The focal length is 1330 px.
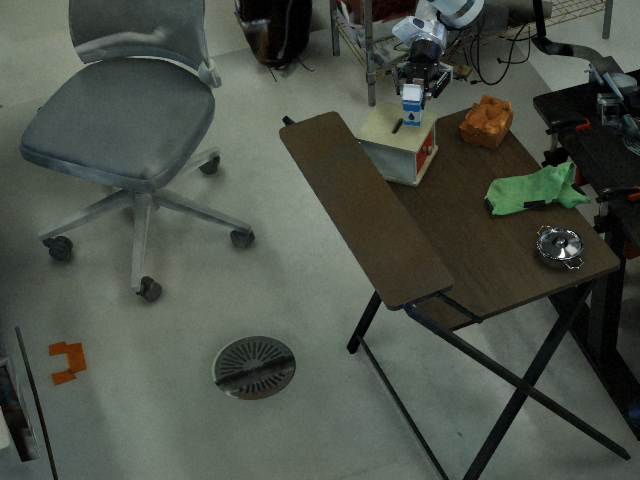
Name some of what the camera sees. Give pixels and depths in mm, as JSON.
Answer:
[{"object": "green cloth", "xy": [515, 188], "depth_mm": 3047}, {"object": "orange-brown block", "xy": [475, 129], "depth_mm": 3147}, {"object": "silver pot lid", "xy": [568, 240], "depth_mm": 2878}]

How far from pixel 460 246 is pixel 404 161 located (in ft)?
0.84

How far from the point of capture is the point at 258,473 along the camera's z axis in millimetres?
3394

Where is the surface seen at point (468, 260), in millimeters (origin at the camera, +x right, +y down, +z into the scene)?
(325, 45, 2904)

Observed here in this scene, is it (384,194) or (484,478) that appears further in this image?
(484,478)

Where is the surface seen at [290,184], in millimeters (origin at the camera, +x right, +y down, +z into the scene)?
(-93, -175, 4186)

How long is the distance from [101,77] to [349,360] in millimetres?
1073

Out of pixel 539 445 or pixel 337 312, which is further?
pixel 337 312

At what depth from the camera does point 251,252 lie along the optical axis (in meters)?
3.98

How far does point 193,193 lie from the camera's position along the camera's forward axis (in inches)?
164.66

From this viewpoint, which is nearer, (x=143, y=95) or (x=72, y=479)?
(x=72, y=479)

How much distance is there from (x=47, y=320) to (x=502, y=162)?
146.3 cm

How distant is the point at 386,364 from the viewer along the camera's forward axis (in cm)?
363.0

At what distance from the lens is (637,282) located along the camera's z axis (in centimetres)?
379.5

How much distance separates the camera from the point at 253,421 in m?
3.52

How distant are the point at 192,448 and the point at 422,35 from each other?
1229mm

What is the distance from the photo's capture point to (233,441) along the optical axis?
3472mm

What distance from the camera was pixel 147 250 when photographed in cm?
400.9
